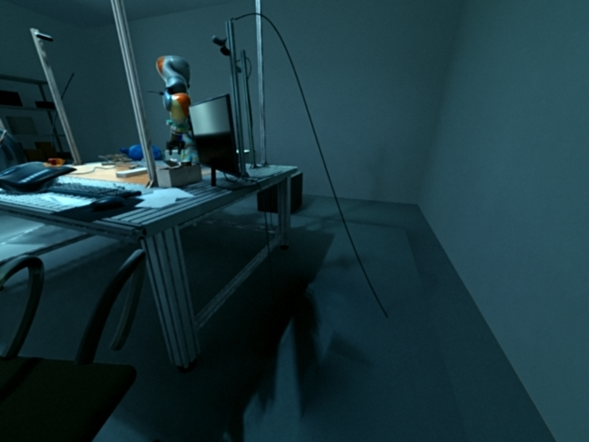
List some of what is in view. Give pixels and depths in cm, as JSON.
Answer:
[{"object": "computer mouse", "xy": [100, 205], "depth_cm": 80.2}, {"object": "chair", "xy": [88, 389], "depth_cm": 53.3}, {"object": "cardboard box", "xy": [168, 181], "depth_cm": 114.0}, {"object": "keyboard", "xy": [65, 189], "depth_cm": 101.8}]

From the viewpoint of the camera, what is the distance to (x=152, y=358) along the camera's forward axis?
109.3 centimetres

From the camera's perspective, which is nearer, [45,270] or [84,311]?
[84,311]

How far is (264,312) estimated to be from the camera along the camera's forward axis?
1.389 m

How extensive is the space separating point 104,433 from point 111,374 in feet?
1.678

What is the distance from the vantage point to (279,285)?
163.4cm

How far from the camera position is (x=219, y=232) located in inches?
98.63

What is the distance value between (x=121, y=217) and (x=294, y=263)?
1.343 meters

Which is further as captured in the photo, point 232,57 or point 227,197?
point 232,57

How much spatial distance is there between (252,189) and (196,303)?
0.815 metres

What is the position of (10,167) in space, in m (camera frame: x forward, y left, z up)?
(1.167, 1.449, 0.274)

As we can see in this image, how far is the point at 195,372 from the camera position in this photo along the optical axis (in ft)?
3.397

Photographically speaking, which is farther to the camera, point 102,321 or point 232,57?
point 232,57

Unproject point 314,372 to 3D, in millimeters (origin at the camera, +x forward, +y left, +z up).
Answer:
(1043, -90, -687)

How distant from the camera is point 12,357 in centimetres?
60.6

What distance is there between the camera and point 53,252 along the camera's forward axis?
203.2cm

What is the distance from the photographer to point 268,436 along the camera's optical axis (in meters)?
0.818

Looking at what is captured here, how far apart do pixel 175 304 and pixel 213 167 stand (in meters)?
0.643
